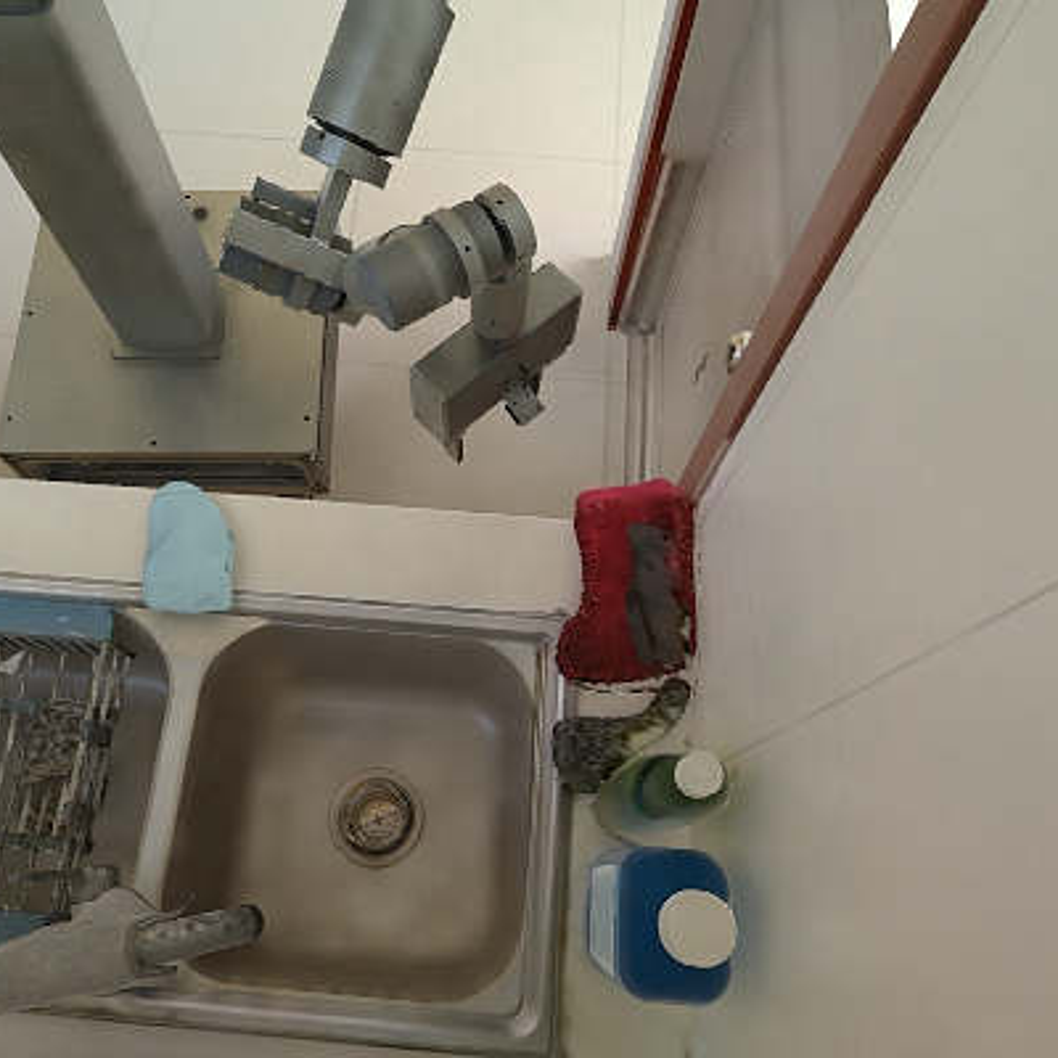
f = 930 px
Prompt: Before I pick it up, is the sink drain strainer at (x=390, y=813) wider than 19 cm?
a: Yes
b: No
Response: b

Prompt: How far away from the viewer does the grey hanging cloth at (x=99, y=950) sit?
a: 55.1 cm
b: 120.1 cm
Response: a

Prompt: Which is farther away in this picture, the steel tap at (x=212, y=937) or the red cleaning cloth at (x=596, y=628)?
a: the red cleaning cloth
b: the steel tap
Response: a

Prompt: Edge to edge, how wide is the light blue cloth at (x=189, y=559)?
a: 5.7 cm
b: 9.2 cm
Response: b

Prompt: Which of the light blue cloth at (x=189, y=559) and the blue detergent bottle at (x=636, y=932) is the camera farther from?
a: the light blue cloth
b: the blue detergent bottle
Response: a

Prompt: How far does the sink drain strainer at (x=390, y=813) lie from the point of view of this shot?
a: 157.1 cm
b: 221.4 cm
c: 79.1 cm
d: 111.5 cm
Response: d

